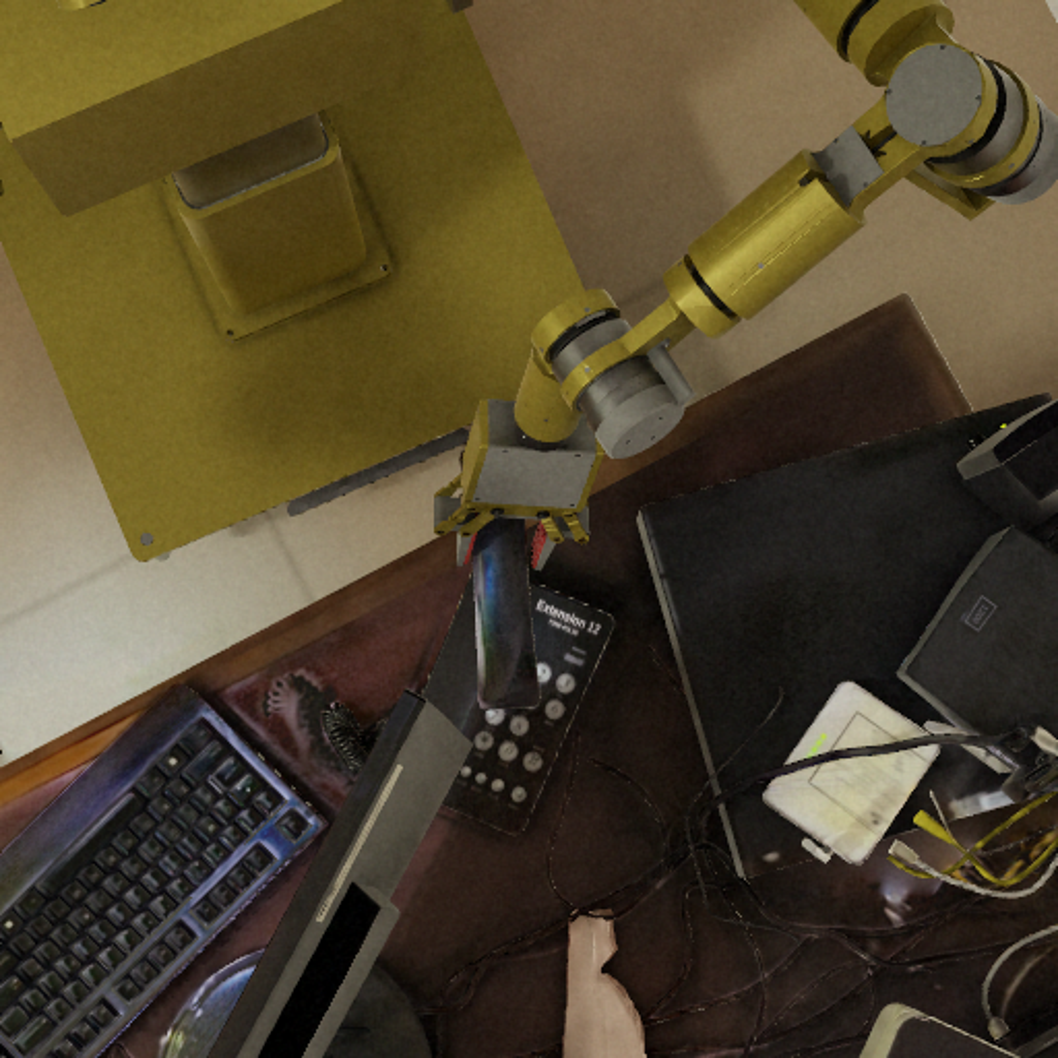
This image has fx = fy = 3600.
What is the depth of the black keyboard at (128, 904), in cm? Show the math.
Real size ≈ 17.5 cm
Edges: (39, 815), (188, 964)
Size in pixels = √((188 - 39)² + (964 - 815)²) = 211 px
Distance from the camera = focal length · real size / size in pixels = 3600 · 17.5 / 211 = 298.6 cm
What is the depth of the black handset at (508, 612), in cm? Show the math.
Real size ≈ 4.3 cm
Edges: (475, 614), (530, 611)
Size in pixels = √((530 - 475)² + (614 - 611)²) = 55 px
Distance from the camera = focal length · real size / size in pixels = 3600 · 4.3 / 55 = 281.5 cm
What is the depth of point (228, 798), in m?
2.939
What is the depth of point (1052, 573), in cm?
280.3
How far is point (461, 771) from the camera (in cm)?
293.6
